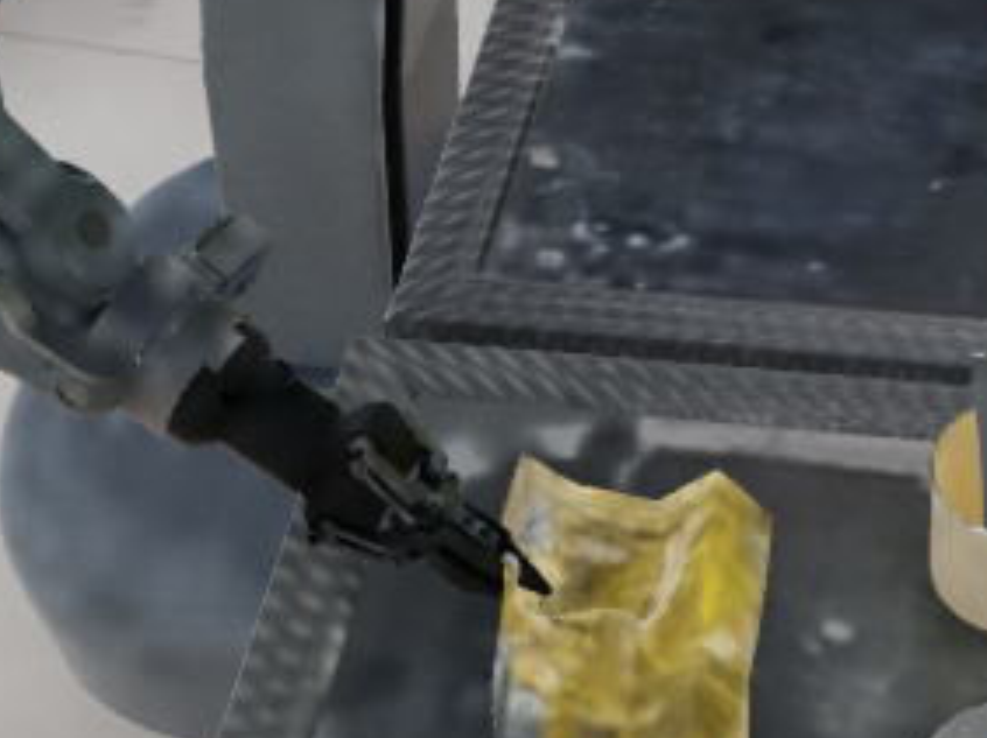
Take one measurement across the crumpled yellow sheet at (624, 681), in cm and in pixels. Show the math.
Real size ≈ 12.6 cm
Opposite edges: (493, 670), (748, 693)
Size in pixels = √((748 - 493)² + (693 - 670)²) = 256 px
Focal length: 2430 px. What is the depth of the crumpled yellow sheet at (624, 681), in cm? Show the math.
Distance = focal length × real size / size in pixels = 2430 × 12.6 / 256 = 119.6 cm
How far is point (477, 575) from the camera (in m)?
1.212
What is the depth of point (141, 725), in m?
1.962
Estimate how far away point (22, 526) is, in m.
1.878
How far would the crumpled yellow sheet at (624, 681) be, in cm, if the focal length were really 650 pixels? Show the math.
Distance = focal length × real size / size in pixels = 650 × 12.6 / 256 = 32.0 cm
